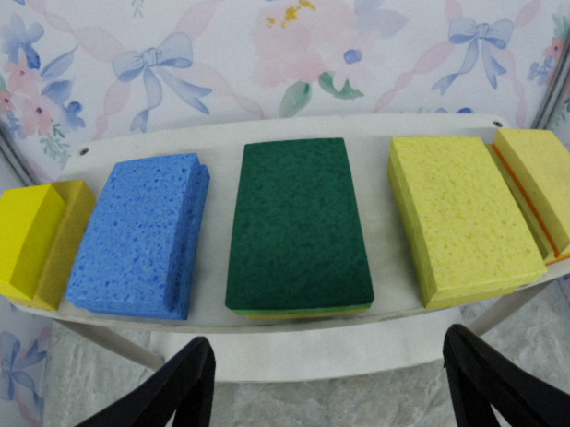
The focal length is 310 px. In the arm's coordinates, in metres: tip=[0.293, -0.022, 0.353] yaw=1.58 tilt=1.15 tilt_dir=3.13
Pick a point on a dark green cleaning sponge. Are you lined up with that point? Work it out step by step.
Dark green cleaning sponge: pixel (290, 244)
Going straight down, the gripper lands at: (323, 404)
Gap right in the image ≈ -0.015 m
Gap up in the image ≈ 0.060 m
Image right, in the arm's axes = (cos(yaw), sin(yaw)) = (cos(1.58), sin(1.58)) = (-0.009, 1.000)
Image up, in the arm's axes = (-sin(yaw), cos(yaw)) = (-1.000, -0.009)
Move = gap right * image right + gap up * image up = -0.015 * (-0.009, 1.000) + 0.060 * (-1.000, -0.009) = (-0.060, -0.016) m
Target = tip + move = (0.293, -0.022) + (-0.060, -0.016) = (0.233, -0.038) m
Distance to move = sqrt((-0.060)^2 + (-0.016)^2) = 0.062 m
Lined up (within 0.02 m)? 0.062 >= 0.02, so no
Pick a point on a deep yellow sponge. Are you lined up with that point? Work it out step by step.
Deep yellow sponge: pixel (70, 232)
Going straight down, the gripper lands at: (323, 404)
Gap right in the image ≈ -0.192 m
Gap up in the image ≈ 0.081 m
Image right, in the arm's axes = (cos(yaw), sin(yaw)) = (cos(1.58), sin(1.58)) = (-0.009, 1.000)
Image up, in the arm's axes = (-sin(yaw), cos(yaw)) = (-1.000, -0.009)
Move = gap right * image right + gap up * image up = -0.192 * (-0.009, 1.000) + 0.081 * (-1.000, -0.009) = (-0.079, -0.193) m
Target = tip + move = (0.293, -0.022) + (-0.079, -0.193) = (0.214, -0.215) m
Distance to move = sqrt((-0.079)^2 + (-0.193)^2) = 0.209 m
Lined up (within 0.02 m)? 0.209 >= 0.02, so no
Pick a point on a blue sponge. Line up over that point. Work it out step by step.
Blue sponge: pixel (133, 262)
Going straight down, the gripper lands at: (323, 404)
Gap right in the image ≈ -0.110 m
Gap up in the image ≈ 0.052 m
Image right, in the arm's axes = (cos(yaw), sin(yaw)) = (cos(1.58), sin(1.58)) = (-0.009, 1.000)
Image up, in the arm's axes = (-sin(yaw), cos(yaw)) = (-1.000, -0.009)
Move = gap right * image right + gap up * image up = -0.110 * (-0.009, 1.000) + 0.052 * (-1.000, -0.009) = (-0.051, -0.110) m
Target = tip + move = (0.293, -0.022) + (-0.051, -0.110) = (0.242, -0.132) m
Distance to move = sqrt((-0.051)^2 + (-0.110)^2) = 0.121 m
Lined up to begin with (within 0.02 m)? 0.121 >= 0.02, so no
